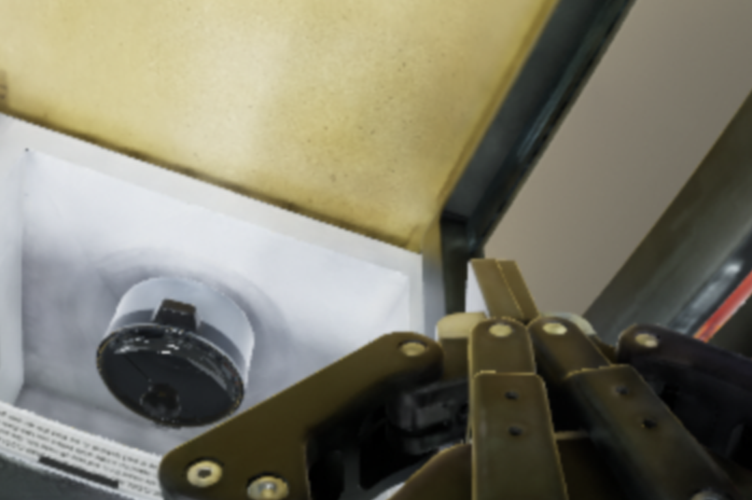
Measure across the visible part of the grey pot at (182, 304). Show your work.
Actual size ≈ 11.4 cm
Edges: (123, 297), (252, 351)
Apparent size = √((252 − 123)² + (351 − 297)²) = 140 px
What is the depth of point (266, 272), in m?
0.502
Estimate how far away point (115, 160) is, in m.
0.466
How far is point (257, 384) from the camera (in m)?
0.595
